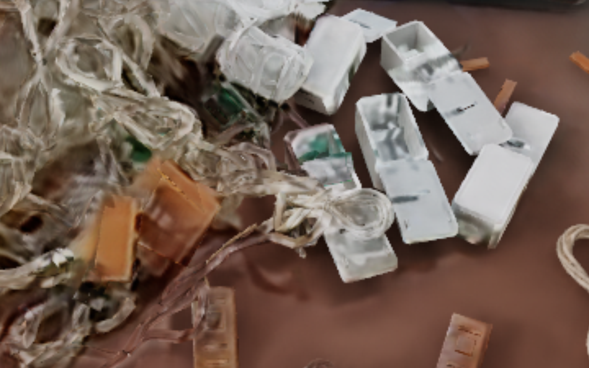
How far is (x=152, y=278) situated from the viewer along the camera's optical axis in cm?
21.6

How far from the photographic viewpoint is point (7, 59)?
22.8cm

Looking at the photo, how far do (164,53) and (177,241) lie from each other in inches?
2.45

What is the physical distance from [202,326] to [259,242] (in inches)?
1.13

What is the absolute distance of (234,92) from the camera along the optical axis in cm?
24.3

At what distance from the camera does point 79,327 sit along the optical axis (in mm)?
208

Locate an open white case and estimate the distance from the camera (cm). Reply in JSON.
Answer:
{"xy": [395, 157], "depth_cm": 24.5}

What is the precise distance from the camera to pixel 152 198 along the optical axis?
8.40 inches

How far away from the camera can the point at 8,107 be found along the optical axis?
0.760ft

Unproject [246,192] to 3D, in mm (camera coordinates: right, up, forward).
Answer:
(-13, -2, 224)

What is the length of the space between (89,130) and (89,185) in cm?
1.6

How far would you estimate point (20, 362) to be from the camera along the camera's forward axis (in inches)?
8.05

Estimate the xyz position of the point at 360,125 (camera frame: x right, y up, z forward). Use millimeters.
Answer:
(20, 17, 243)

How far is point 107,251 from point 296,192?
52 mm

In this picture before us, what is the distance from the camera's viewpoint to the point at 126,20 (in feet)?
0.747
